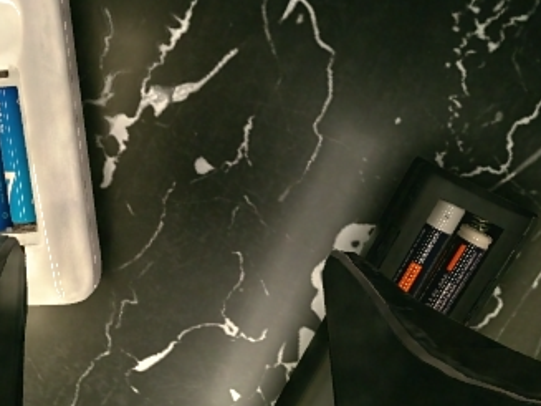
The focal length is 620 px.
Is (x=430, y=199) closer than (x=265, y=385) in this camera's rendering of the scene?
Yes

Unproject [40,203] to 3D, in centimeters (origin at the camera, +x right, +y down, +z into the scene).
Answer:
(-7.2, 0.0, 18.8)

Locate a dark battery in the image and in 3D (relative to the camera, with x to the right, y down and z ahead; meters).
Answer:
[409, 277], at (0.043, 0.023, 0.198)

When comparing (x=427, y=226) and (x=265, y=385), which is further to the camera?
(x=265, y=385)

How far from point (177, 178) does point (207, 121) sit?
0.85 inches

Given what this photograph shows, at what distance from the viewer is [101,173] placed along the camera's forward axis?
0.208 metres

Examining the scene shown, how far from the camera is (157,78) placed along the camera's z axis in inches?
7.90

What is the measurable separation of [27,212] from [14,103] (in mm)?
34

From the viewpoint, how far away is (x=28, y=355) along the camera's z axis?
0.729 ft

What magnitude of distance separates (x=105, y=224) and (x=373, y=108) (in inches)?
3.85

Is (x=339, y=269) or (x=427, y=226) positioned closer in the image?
(x=339, y=269)

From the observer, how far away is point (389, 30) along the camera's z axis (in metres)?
0.196

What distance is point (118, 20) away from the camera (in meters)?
0.197

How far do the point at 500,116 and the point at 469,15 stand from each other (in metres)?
0.032

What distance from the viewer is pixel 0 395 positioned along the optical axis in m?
0.108

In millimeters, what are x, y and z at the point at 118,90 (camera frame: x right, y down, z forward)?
(-51, -37, 202)

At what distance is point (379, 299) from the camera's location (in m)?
0.110

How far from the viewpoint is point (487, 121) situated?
201 mm
